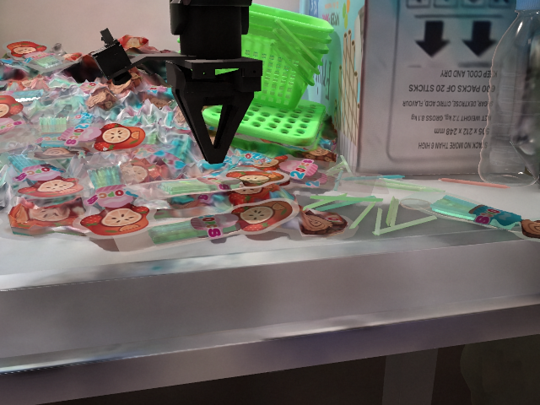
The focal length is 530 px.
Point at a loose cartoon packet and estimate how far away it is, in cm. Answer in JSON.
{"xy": [529, 231], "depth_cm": 46.6}
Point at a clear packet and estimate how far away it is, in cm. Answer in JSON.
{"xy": [312, 170], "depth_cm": 59.7}
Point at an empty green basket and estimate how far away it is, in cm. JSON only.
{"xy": [283, 20], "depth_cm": 68.1}
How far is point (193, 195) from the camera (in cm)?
52.7
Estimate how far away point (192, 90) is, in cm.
46.9
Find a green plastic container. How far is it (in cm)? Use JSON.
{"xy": [266, 128], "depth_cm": 64.9}
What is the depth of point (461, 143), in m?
0.637
